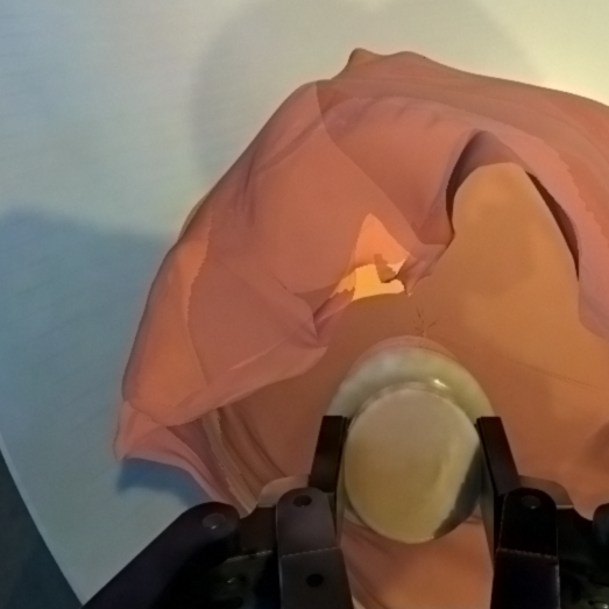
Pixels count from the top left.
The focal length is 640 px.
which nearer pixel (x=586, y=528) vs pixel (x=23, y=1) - Pixel (x=586, y=528)
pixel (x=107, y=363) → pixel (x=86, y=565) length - 8.0 centimeters
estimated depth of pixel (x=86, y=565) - 31.9 centimeters
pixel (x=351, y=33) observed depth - 30.4 centimeters
